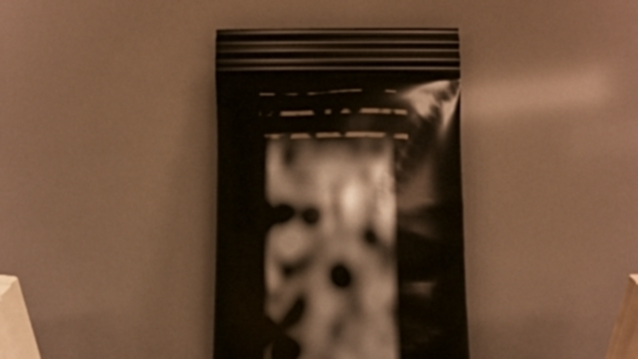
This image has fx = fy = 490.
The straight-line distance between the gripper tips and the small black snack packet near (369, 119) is 1.7 inches.
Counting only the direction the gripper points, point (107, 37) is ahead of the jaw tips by 2.5 inches.
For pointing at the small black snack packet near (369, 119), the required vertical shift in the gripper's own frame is up.
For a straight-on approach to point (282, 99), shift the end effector 0.4 inches to the left and 1.1 inches up.
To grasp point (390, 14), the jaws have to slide right.
